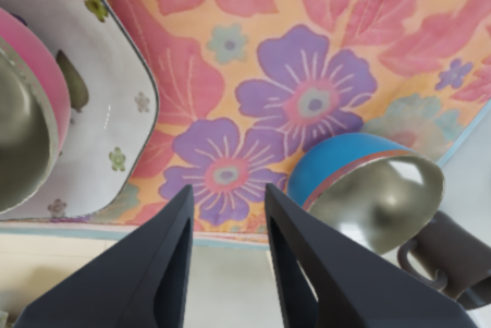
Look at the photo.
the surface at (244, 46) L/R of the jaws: Right
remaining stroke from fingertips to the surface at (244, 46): 10.4 centimeters
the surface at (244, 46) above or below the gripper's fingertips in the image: Above
